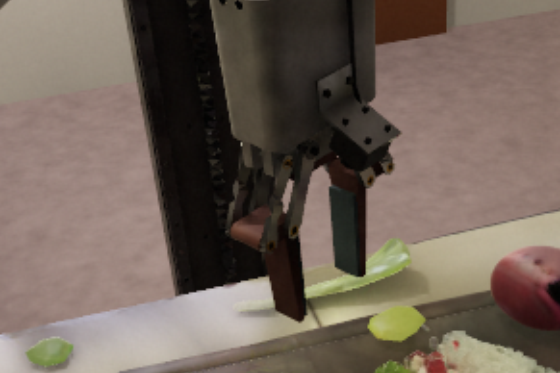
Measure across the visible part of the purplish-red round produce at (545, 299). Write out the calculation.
Physical size ≈ 5.3 cm
Edge pixels: (545, 246), (545, 330)
Apparent size = 330 - 246 = 84 px
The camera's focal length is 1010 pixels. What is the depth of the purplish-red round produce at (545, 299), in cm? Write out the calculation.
Depth = focal length * physical size / apparent size = 1010 * 5.3 / 84 = 63.7 cm
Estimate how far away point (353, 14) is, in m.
0.511
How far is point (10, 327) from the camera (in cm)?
221.8
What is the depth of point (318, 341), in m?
0.664
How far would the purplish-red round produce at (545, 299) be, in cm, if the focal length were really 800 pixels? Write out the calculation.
Depth = focal length * physical size / apparent size = 800 * 5.3 / 84 = 50.5 cm
